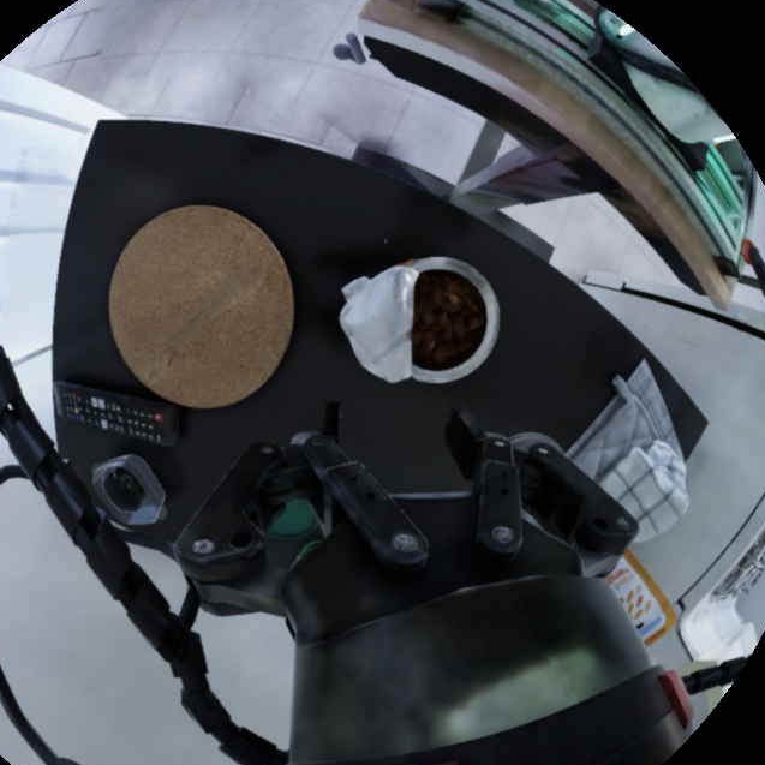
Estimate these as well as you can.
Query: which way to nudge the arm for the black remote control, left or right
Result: left
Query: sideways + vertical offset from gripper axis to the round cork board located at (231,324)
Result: left 4.6 in / up 1.1 in
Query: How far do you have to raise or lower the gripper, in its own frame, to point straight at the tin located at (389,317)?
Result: up 1.7 in
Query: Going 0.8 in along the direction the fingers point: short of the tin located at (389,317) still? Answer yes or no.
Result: yes
